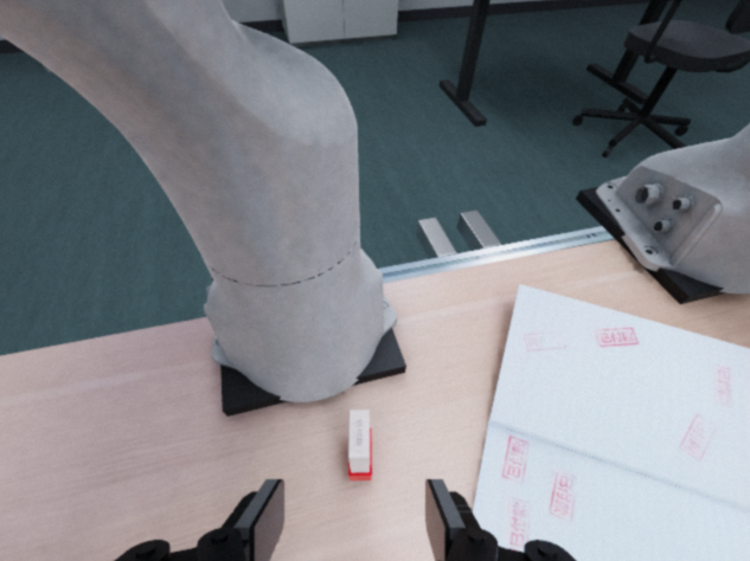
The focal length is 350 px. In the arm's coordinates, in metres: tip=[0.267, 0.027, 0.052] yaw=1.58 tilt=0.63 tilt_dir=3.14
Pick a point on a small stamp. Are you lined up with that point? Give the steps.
Small stamp: at (356, 452)
Where the gripper would land if it went straight down: (360, 532)
Error right in the image ≈ -0.003 m
Error up in the image ≈ 0.042 m
Image right, in the arm's axes = (cos(yaw), sin(yaw)) = (cos(1.58), sin(1.58)) = (-0.009, 1.000)
Image up, in the arm's axes = (-sin(yaw), cos(yaw)) = (-1.000, -0.009)
Move = error right × image right + error up × image up = -0.003 × (-0.009, 1.000) + 0.042 × (-1.000, -0.009) = (-0.042, -0.003) m
New position = tip + move = (0.267, 0.027) + (-0.042, -0.003) = (0.225, 0.024) m
Length of the move = √((-0.042)² + (-0.003)²) = 0.042 m
Lined up (within 0.02 m)? 0.042 ≥ 0.02, so no
